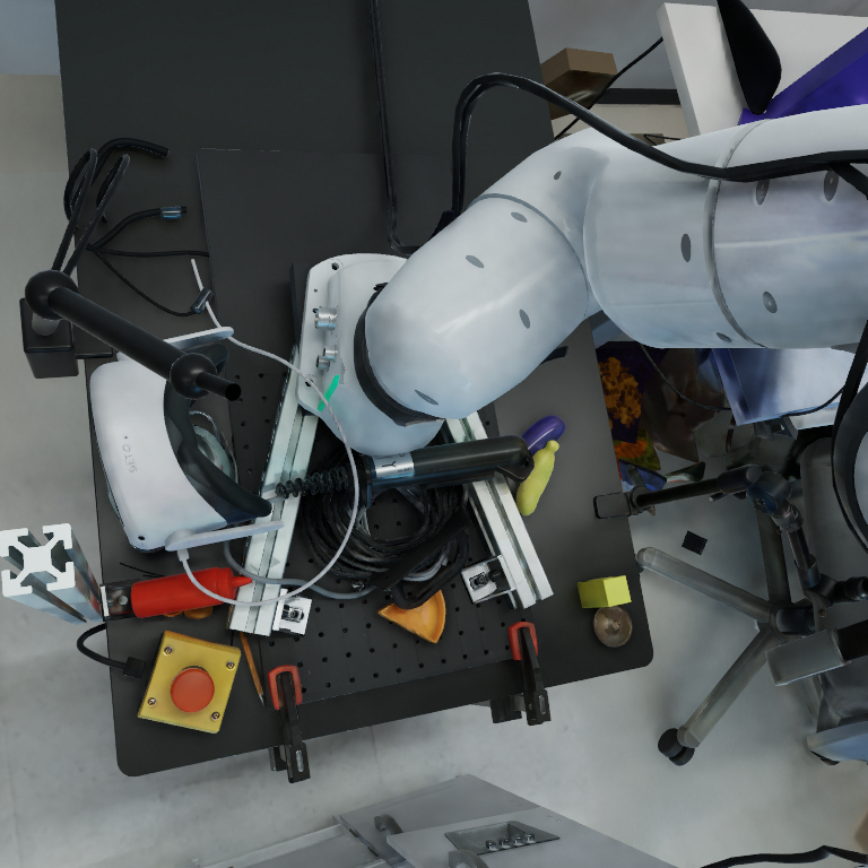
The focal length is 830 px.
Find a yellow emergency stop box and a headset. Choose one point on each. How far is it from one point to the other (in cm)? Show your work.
Yellow emergency stop box: pixel (184, 692), depth ~ 71.2 cm
Headset: pixel (174, 506), depth ~ 70.7 cm
Offset across the image ~ 16.0 cm
Depth offset = 71.2 - 70.7 = 0.5 cm
Total distance = sqrt(offset across the image**2 + depth offset**2) = sqrt(16.0**2 + 0.5**2) = 16.0 cm
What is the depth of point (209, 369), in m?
0.48
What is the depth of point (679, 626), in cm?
183.5
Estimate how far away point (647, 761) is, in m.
1.74
